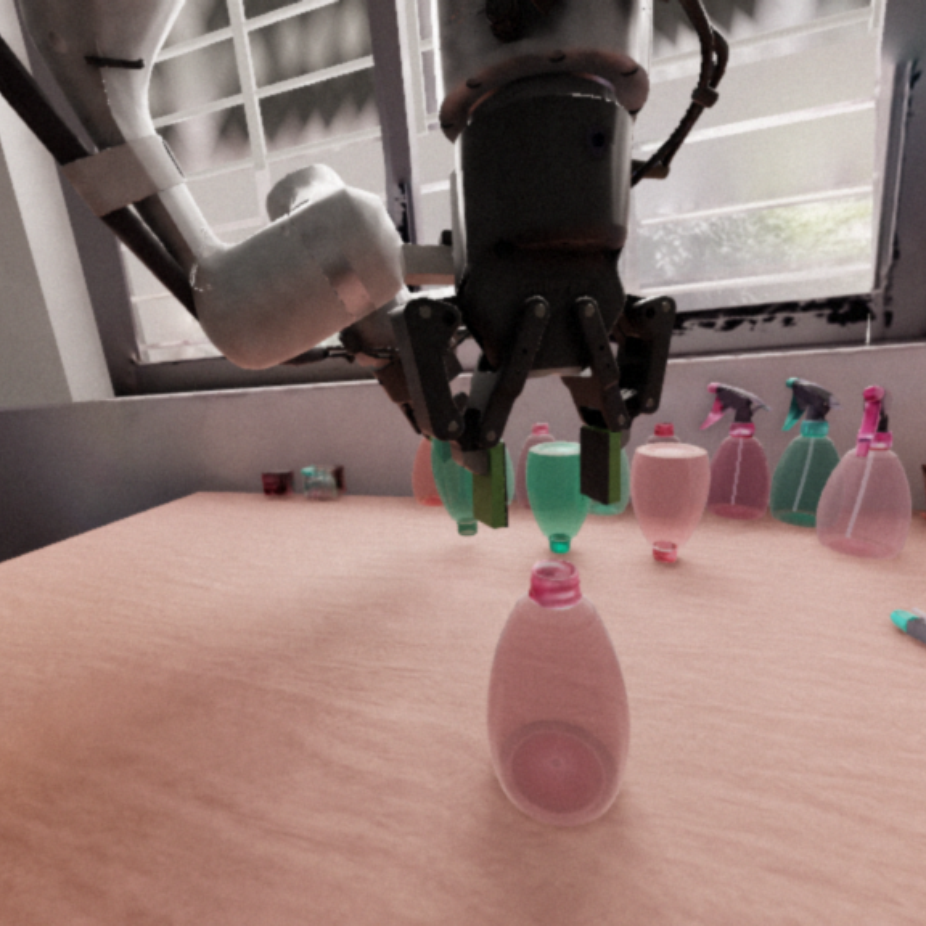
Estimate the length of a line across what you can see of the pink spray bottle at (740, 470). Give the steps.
Actual size ~ 11.7 cm
Edges: (736, 519), (743, 435)
Size in pixels = sqrt((743 - 736)**2 + (519 - 435)**2) = 84 px
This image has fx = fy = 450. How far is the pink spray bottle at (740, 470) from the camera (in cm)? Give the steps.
Depth = focal length * actual size / size in pixels = 450 * 11.7 / 84 = 62.7 cm
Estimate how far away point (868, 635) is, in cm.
38.7
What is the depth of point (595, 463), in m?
0.24
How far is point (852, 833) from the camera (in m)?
0.24
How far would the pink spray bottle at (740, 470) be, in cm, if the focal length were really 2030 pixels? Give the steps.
Depth = focal length * actual size / size in pixels = 2030 * 11.7 / 84 = 282.8 cm
